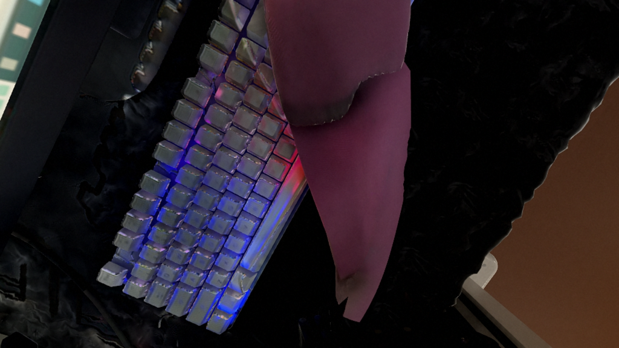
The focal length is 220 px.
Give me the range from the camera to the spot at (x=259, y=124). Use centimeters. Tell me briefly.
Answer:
From the lens, the spot at (x=259, y=124) is about 18.2 cm away.
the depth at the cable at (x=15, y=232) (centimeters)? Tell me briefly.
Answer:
Measured from the camera, the cable at (x=15, y=232) is 22.4 cm away.
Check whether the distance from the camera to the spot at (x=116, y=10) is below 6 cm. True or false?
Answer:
false
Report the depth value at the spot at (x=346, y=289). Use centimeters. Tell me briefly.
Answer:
Along the camera's viewing axis, the spot at (x=346, y=289) is 18.5 cm out.
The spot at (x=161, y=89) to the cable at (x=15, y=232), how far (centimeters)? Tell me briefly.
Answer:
Straight-line distance, the spot at (x=161, y=89) to the cable at (x=15, y=232): 21.1 cm.
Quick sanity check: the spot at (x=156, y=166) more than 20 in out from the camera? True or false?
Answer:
false
